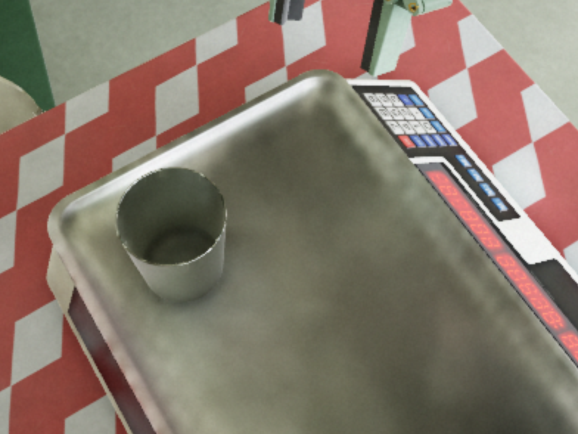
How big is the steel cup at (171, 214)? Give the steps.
True size ≈ 9.1 cm
Opposite edges: (171, 166), (171, 301)
Apparent size = 301 - 166 = 135 px
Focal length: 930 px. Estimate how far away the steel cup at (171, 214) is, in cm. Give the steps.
Depth = focal length × true size / apparent size = 930 × 9.1 / 135 = 62.7 cm
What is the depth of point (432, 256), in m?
0.625
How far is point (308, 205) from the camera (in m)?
0.647
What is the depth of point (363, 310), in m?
0.609
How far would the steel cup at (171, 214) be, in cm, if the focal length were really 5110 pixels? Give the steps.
Depth = focal length × true size / apparent size = 5110 × 9.1 / 135 = 344.5 cm
